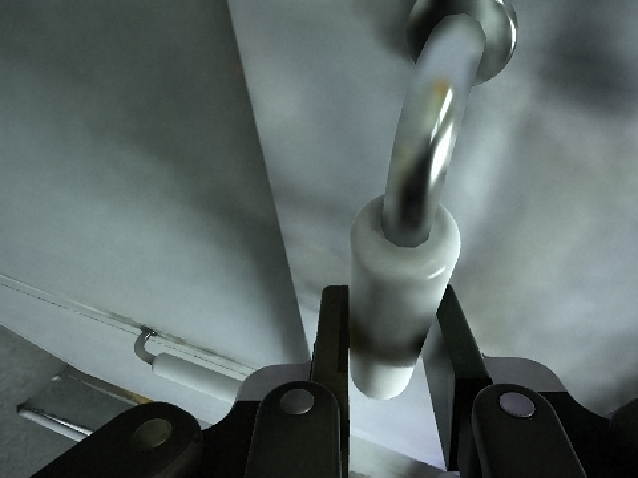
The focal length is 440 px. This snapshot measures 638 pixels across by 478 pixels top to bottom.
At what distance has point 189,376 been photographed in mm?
361

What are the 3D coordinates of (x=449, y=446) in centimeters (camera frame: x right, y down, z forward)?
(2.3, 3.7, 7.5)

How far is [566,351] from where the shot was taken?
4.88 inches

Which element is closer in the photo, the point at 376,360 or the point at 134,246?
the point at 376,360

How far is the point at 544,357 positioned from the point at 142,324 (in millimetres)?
339

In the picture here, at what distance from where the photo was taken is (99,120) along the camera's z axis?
150mm

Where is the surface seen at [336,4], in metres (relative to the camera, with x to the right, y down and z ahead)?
(0.003, -0.036, 0.067)

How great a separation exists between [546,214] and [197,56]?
0.291 feet

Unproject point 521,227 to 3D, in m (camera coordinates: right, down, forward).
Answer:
(0.043, -0.002, 0.090)

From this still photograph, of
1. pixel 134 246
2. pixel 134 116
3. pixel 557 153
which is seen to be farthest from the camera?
pixel 134 246

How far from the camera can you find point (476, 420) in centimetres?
6.1

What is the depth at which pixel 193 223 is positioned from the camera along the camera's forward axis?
0.187m

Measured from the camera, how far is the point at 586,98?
0.063 metres

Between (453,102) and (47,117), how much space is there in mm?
159

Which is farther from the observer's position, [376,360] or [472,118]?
[376,360]

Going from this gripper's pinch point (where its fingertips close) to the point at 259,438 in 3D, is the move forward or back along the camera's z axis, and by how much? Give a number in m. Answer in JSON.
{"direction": "back", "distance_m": 0.050}

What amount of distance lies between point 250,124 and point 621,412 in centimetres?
10.5

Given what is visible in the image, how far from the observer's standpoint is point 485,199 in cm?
8.8

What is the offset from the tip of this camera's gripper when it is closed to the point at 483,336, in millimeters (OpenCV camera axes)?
(36, 11, 29)

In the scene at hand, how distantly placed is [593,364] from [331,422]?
103mm

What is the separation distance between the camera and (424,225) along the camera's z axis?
0.062 meters

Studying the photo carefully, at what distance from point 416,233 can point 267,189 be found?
3.49 inches

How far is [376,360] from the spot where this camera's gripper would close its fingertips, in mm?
14

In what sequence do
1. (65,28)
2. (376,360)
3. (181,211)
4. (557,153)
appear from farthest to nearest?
(181,211), (65,28), (376,360), (557,153)

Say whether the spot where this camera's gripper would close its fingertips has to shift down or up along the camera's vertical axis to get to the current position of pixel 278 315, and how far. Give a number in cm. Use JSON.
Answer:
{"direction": "down", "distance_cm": 2.1}

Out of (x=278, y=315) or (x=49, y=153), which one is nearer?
(x=49, y=153)

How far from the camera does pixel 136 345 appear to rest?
38.4 centimetres
